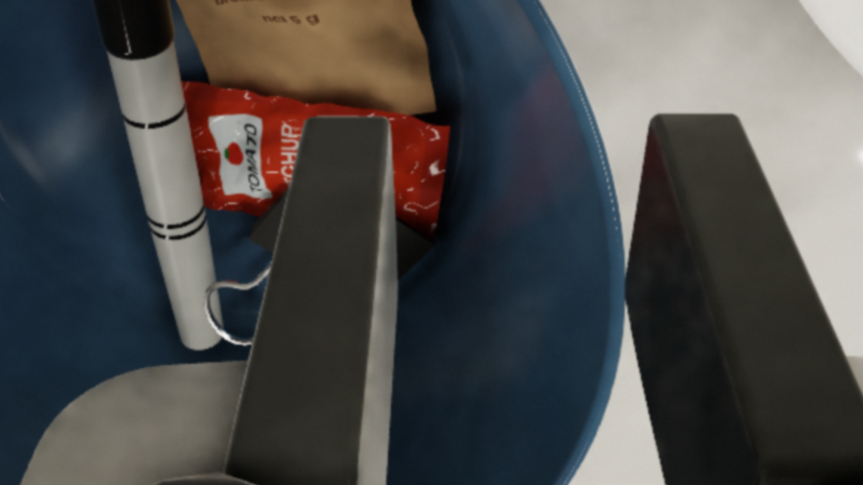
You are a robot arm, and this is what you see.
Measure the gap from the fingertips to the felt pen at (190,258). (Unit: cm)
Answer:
It's 12.8 cm.
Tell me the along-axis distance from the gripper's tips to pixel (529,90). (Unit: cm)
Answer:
5.4 cm forward.
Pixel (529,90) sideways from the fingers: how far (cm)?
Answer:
Best guess: 0.6 cm to the right.
